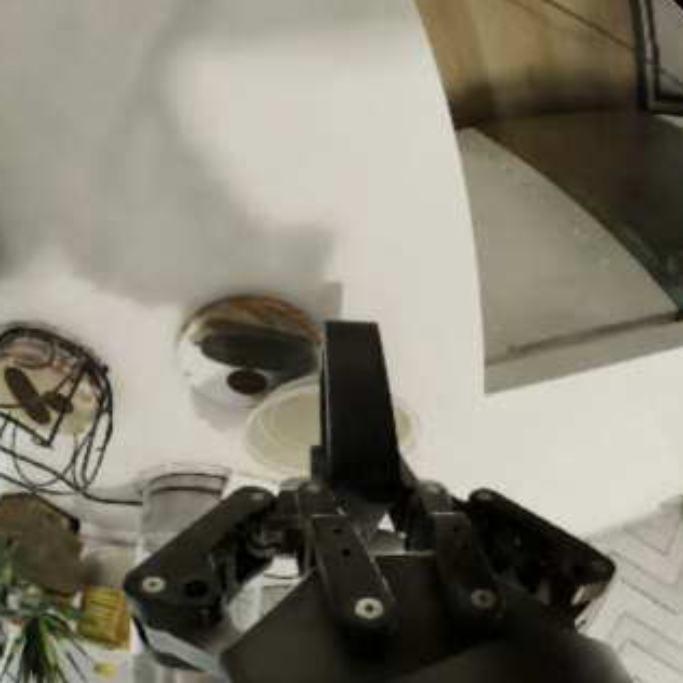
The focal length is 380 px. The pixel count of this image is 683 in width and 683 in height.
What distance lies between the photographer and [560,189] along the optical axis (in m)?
0.541

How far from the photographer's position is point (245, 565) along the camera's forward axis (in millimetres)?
104

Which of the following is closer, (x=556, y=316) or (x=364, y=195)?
(x=364, y=195)

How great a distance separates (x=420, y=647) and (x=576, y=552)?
6.1 cm

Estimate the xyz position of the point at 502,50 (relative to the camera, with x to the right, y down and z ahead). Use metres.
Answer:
(0.452, -0.810, 0.788)

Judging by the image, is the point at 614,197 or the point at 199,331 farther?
the point at 614,197

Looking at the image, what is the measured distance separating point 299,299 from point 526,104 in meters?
1.108

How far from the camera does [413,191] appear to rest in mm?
184

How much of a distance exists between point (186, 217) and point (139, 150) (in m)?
0.045

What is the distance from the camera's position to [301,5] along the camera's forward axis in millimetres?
119

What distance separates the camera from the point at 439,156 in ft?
0.562

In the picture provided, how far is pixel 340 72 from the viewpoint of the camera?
0.465ft

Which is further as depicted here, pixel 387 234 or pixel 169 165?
pixel 387 234

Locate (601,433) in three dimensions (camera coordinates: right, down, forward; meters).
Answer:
(0.298, 0.088, 0.358)

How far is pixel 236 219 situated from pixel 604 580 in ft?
0.695

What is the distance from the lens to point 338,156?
0.557 feet

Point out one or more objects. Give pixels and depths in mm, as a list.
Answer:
- potted plant [46, 539]: 385 mm

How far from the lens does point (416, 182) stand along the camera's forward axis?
0.181 meters
